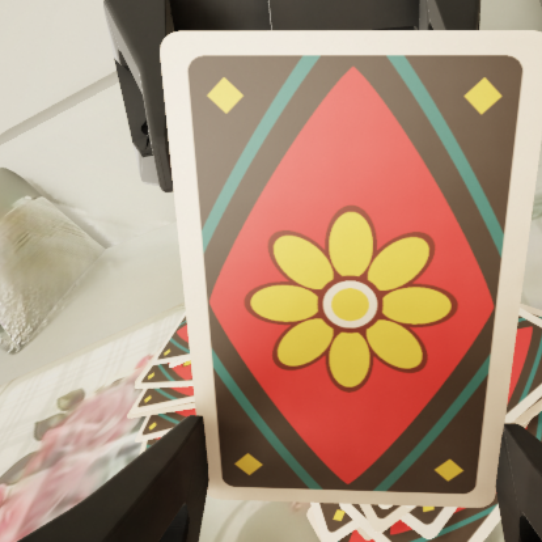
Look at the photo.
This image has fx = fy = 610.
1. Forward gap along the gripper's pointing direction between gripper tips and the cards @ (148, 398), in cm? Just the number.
18.4
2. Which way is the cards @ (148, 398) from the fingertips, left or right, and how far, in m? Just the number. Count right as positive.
-0.109
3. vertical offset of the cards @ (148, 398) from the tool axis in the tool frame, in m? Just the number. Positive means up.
-0.143
